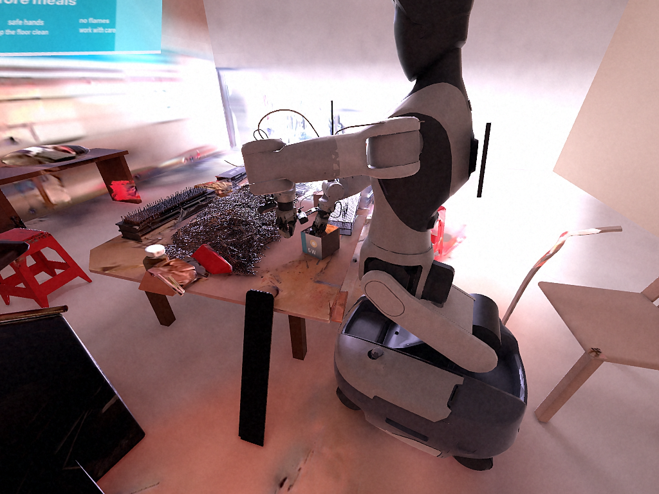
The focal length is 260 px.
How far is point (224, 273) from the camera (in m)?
1.123
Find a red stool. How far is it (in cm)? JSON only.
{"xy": [44, 240], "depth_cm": 163.2}
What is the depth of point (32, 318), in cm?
102.0
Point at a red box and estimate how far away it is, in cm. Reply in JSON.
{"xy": [206, 261], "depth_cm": 115.4}
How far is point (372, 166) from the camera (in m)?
0.598
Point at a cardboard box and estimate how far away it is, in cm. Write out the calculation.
Pixel: (327, 238)
Opposite edges: (301, 244), (339, 241)
Size in pixels = sqrt((339 - 301)^2 + (244 - 241)^2) = 38 px
Actual size ≈ 18.2 cm
Distance from the camera = focal length * actual size / size in pixels = 260 * 18.2 / 38 = 124.5 cm
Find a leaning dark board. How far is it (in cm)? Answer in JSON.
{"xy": [256, 399], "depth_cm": 101.6}
